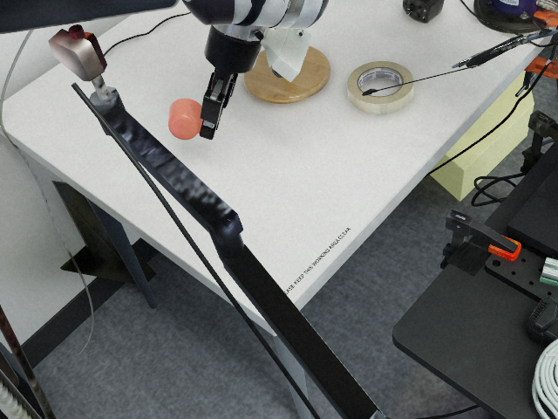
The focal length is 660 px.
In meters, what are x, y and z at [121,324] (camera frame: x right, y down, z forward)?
(-0.430, 0.313, 1.816)

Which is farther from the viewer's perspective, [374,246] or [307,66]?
[374,246]

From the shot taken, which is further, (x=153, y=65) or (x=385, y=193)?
(x=153, y=65)

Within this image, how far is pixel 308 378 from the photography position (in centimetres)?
164.8

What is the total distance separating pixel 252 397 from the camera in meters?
1.634

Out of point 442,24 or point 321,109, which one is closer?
point 321,109

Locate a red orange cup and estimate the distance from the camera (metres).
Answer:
(189, 113), 0.997 metres

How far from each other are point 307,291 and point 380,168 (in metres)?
0.252

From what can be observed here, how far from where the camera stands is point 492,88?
3.799 feet

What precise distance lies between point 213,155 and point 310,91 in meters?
0.216

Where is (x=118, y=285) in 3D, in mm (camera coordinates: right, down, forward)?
(-455, 216, 1881)

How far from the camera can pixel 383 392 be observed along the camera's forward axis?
1.601m

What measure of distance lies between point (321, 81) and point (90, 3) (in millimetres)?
741

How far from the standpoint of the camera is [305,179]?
3.536 ft

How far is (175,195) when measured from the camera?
0.494 m

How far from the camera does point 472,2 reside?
4.340 feet

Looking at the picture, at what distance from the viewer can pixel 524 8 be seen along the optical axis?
123.4cm

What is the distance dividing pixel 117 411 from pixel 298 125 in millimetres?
926
